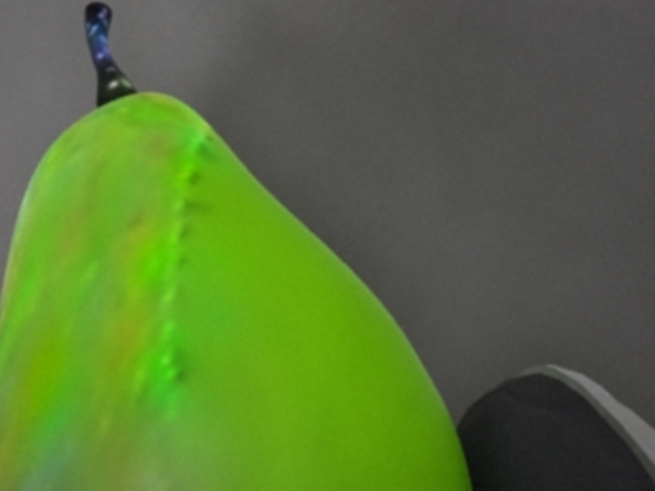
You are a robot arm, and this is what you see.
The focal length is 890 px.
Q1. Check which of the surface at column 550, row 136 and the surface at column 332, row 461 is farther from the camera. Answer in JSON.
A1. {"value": "surface at column 550, row 136"}

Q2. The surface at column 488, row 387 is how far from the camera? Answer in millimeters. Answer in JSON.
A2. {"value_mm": 160}

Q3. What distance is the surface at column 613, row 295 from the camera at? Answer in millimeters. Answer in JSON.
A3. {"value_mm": 155}

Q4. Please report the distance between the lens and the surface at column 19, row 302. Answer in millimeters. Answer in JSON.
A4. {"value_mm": 100}

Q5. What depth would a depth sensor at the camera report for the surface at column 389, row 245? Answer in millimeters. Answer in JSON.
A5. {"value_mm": 161}

